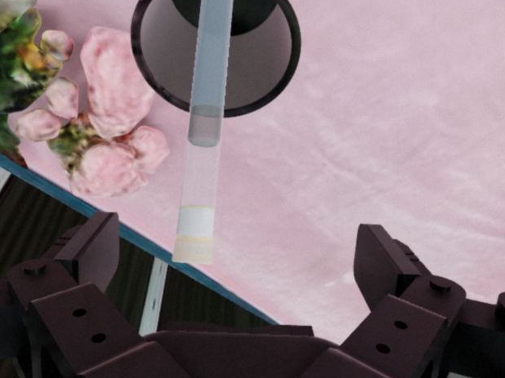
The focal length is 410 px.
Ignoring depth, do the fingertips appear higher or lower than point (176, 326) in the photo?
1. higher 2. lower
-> 1
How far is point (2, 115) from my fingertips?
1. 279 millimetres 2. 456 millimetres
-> 1
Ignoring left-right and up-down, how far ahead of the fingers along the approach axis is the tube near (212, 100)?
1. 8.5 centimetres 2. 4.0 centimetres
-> 1
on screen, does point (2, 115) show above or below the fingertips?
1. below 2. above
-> 2
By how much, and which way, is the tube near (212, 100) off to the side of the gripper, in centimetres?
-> left 1.5 centimetres
